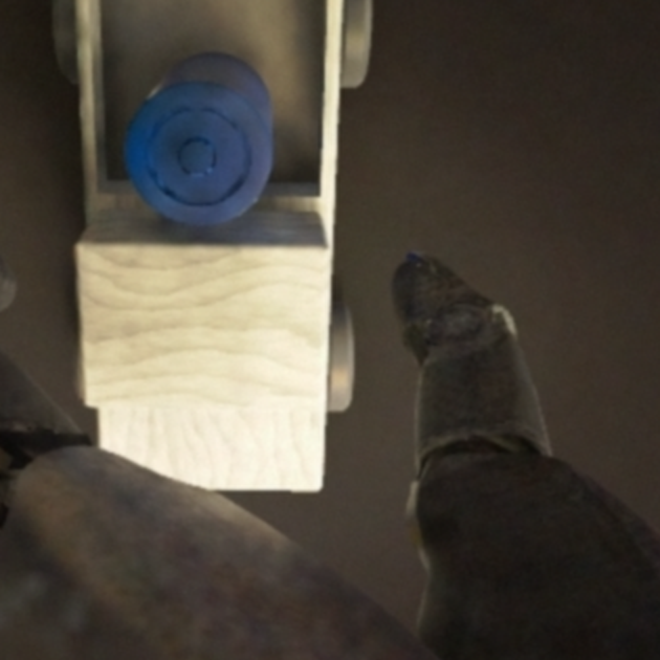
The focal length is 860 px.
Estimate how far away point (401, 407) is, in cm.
31.5
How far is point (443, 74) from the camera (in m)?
0.278
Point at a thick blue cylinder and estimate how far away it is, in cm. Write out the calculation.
Pixel: (181, 145)
Edges: (126, 138), (272, 138)
Size in the image = 272 − 126 = 146 px
True size ≈ 3.3 cm
Distance from the camera = focal length × true size ÷ size in the image = 860 × 3.3 ÷ 146 = 19.4 cm
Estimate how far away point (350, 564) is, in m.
0.337
